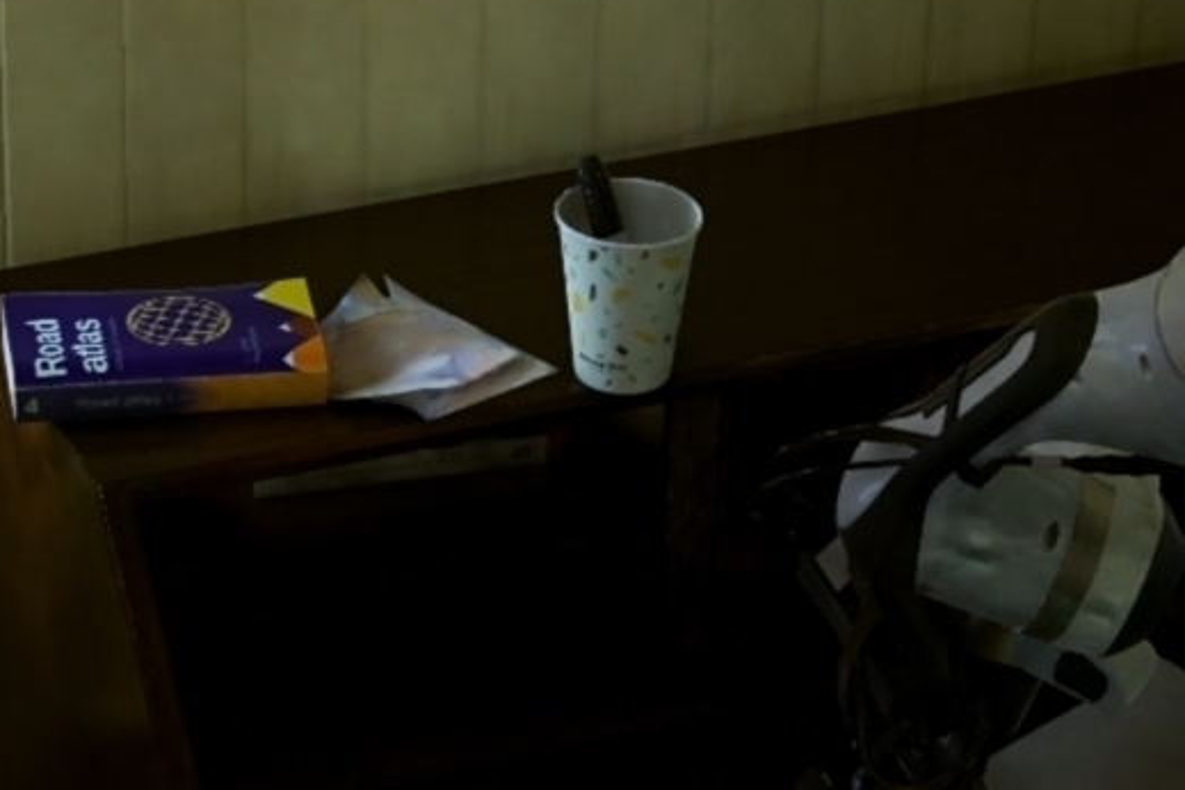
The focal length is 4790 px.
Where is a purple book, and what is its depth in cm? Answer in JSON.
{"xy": [179, 329], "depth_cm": 294.2}
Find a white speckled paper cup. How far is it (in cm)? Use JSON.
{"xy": [638, 309], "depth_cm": 290.0}
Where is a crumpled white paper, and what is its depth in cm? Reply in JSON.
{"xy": [373, 325], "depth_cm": 299.2}
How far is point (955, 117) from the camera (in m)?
3.265
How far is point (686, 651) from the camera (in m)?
3.069
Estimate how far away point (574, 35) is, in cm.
317.6
